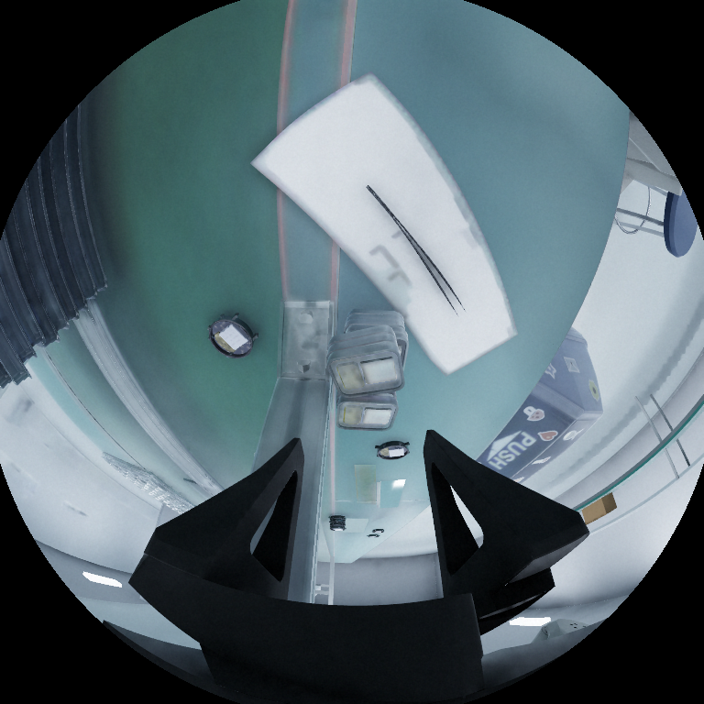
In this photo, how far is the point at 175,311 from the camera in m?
0.196

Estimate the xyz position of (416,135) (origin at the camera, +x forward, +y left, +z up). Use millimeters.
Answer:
(110, -39, 130)

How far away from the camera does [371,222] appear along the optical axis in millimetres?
147

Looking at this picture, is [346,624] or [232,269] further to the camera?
[232,269]

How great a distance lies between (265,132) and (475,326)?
215 millimetres

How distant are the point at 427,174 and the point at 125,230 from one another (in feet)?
0.801

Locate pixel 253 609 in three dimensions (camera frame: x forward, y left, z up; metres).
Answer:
(0.026, 0.017, -0.046)

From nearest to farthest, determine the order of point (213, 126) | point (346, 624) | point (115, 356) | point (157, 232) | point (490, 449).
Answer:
point (346, 624), point (213, 126), point (157, 232), point (115, 356), point (490, 449)

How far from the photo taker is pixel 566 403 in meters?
0.316

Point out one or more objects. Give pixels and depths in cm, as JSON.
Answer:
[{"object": "dark round case", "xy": [234, 334], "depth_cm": 19.9}, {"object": "small grey case", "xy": [380, 368], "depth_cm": 15.0}, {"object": "metal post bracket", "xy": [304, 348], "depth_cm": 18.9}]

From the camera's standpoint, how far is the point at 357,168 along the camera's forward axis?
12.4cm

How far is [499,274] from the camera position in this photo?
6.57 inches

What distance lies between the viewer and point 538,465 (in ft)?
1.387

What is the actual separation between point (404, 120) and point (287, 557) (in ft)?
0.739

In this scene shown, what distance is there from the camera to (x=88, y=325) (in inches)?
7.49

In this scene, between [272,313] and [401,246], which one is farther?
[272,313]

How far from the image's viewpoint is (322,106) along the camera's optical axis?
0.320 ft

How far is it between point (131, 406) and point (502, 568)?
1.521 feet
